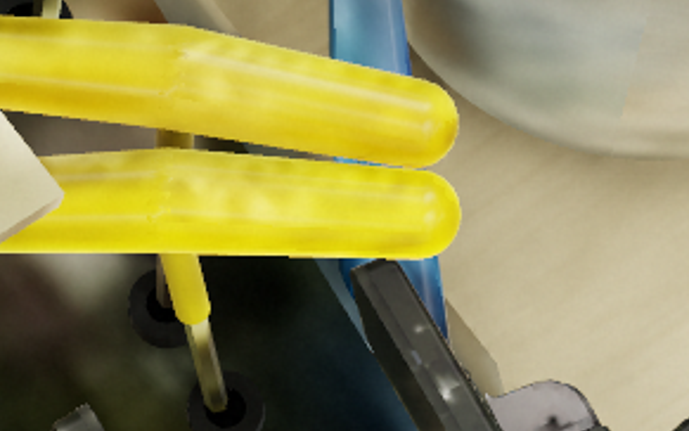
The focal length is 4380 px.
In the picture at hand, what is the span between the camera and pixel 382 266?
0.592 metres

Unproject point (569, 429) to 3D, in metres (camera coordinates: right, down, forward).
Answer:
(0.030, 0.028, 0.578)

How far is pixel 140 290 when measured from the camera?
24.72 inches

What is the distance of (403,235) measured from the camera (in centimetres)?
55.2

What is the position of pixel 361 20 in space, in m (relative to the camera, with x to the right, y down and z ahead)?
(0.002, -0.028, 0.638)

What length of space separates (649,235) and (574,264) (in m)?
0.013

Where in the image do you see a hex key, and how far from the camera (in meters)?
(150, 207), 0.549 meters

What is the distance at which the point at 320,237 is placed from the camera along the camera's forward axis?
0.551m

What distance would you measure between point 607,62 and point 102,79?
0.383 feet

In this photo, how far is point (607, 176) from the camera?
2.244ft

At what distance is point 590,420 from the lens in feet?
1.899

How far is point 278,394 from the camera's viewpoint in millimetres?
631

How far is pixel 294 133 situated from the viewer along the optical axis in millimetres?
553
